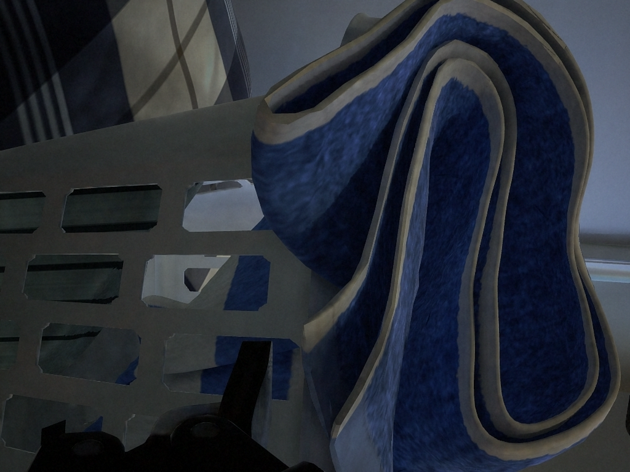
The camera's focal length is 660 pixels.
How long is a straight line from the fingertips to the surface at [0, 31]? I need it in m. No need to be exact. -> About 0.29 meters
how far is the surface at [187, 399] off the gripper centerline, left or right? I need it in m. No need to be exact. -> Left: 0.08 meters
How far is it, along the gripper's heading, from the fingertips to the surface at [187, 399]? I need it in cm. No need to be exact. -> About 7 centimeters
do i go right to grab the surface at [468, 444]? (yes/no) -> Yes
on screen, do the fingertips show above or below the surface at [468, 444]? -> Above
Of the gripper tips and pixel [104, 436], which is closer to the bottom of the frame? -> Pixel [104, 436]
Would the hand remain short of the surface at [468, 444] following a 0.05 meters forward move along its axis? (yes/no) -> No
